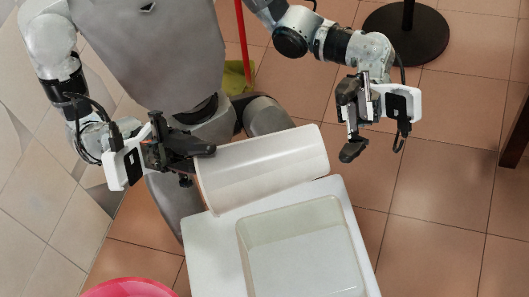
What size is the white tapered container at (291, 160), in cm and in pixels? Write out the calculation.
Actual size ≈ 15.3 cm
Opposite edges: (200, 188), (322, 140)
Apparent size = sqrt((322 - 200)^2 + (188 - 140)^2) = 131 px
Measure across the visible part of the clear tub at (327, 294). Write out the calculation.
Actual size ≈ 16.0 cm
Opposite edges: (245, 286), (358, 256)
Apparent size = sqrt((358 - 245)^2 + (286 - 256)^2) = 117 px
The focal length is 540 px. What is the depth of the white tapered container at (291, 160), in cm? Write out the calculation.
Distance from the camera = focal length * actual size / apparent size = 540 * 15.3 / 131 = 63.1 cm
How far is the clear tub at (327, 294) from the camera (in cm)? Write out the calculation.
Distance from the camera = focal length * actual size / apparent size = 540 * 16.0 / 117 = 73.8 cm
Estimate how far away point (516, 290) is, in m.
1.566
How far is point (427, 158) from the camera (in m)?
1.800
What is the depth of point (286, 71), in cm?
204.8
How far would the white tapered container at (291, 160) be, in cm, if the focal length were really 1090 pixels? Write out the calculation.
Distance from the camera = focal length * actual size / apparent size = 1090 * 15.3 / 131 = 127.3 cm
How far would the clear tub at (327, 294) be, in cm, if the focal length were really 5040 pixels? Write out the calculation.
Distance from the camera = focal length * actual size / apparent size = 5040 * 16.0 / 117 = 689.2 cm
